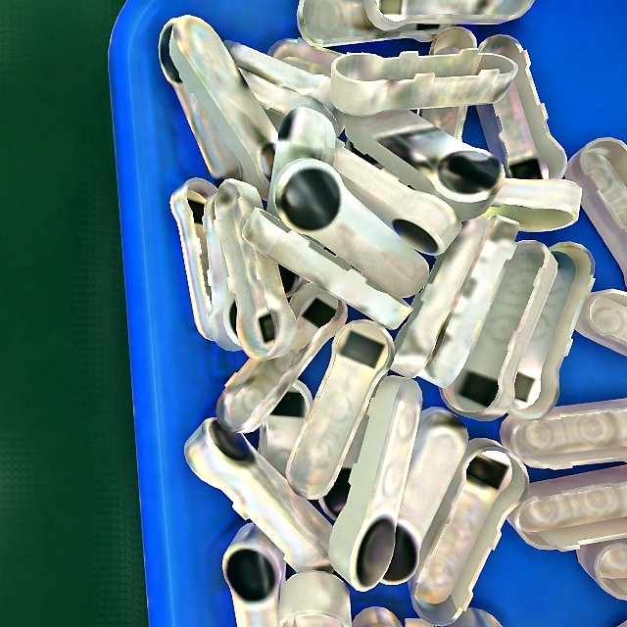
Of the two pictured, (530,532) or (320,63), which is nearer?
(530,532)

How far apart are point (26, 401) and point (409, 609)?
172 millimetres

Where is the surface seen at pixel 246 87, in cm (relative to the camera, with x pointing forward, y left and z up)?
(9.4, 2.1, 7.1)

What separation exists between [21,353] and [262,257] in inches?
5.25

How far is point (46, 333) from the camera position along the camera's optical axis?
134mm

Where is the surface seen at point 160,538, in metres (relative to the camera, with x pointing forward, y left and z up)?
(0.082, 0.042, -0.062)

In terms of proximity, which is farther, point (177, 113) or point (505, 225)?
point (177, 113)

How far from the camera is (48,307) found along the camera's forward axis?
0.135 metres

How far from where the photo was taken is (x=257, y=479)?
0.083m

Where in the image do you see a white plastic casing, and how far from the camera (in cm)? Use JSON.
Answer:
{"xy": [215, 94], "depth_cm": 8.8}

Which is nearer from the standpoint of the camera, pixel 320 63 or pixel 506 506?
pixel 506 506

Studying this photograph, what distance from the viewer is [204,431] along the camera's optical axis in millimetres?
84

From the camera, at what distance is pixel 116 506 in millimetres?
122

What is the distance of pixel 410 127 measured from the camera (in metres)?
0.086

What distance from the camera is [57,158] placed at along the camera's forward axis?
0.140 m

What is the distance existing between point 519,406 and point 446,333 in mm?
37

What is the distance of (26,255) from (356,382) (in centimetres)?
16.2

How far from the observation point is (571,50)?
10.2 cm
